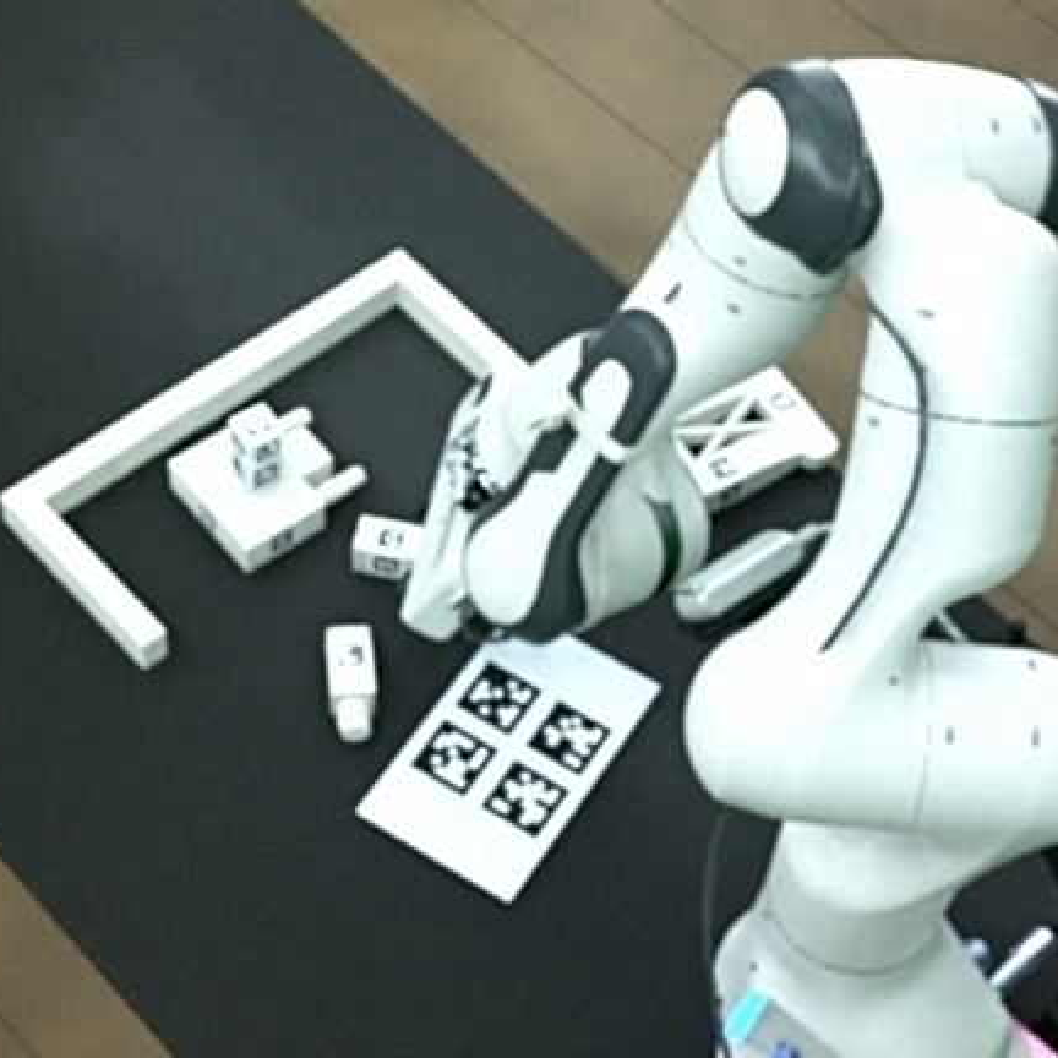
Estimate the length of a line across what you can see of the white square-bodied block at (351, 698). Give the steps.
True size ≈ 8.5 cm
Edges: (351, 626), (351, 739)
Apparent size = 739 - 626 = 113 px
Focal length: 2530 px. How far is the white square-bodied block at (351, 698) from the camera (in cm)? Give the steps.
Distance = focal length · true size / apparent size = 2530 · 8.5 / 113 = 190.3 cm
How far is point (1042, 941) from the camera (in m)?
1.704
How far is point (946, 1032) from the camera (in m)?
1.606
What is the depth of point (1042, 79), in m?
3.347
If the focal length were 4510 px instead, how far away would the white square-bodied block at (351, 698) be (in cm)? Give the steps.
Distance = focal length · true size / apparent size = 4510 · 8.5 / 113 = 339.2 cm
